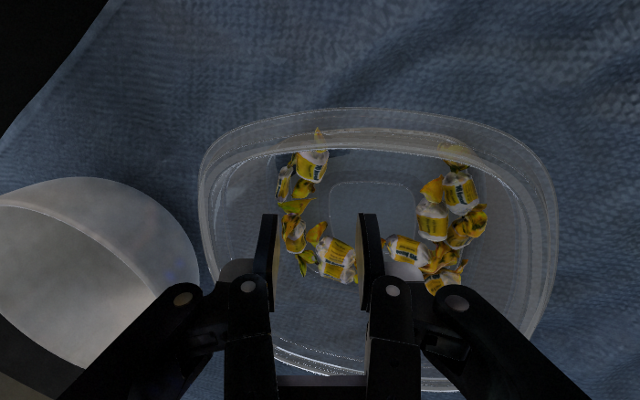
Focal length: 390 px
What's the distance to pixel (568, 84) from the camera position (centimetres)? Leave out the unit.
17.5
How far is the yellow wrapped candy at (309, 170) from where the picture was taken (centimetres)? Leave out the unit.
22.2
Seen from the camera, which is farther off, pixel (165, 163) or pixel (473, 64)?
pixel (165, 163)
